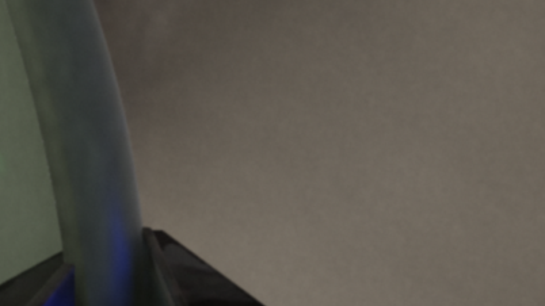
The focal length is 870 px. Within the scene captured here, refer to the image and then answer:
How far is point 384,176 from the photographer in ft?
0.832

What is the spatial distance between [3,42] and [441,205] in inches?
5.76

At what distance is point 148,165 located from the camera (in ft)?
0.978

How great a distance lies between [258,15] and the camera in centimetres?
26.7

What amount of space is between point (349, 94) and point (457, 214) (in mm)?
45

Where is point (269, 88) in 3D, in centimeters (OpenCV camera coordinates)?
(-0.1, -2.0, 26.9)

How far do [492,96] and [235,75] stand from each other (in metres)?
0.080

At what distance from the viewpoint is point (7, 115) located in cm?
13.8

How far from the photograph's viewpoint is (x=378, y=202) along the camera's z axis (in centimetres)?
25.6

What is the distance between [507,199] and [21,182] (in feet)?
0.464

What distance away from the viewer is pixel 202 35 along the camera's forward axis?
0.279 metres

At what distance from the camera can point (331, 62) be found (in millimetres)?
257

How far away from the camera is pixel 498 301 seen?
0.795 feet

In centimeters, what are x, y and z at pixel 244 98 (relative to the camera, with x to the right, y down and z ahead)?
(-0.9, -1.7, 27.4)

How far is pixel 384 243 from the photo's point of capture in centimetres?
25.7

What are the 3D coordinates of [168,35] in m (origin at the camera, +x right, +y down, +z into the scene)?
(-0.034, -0.039, 0.285)
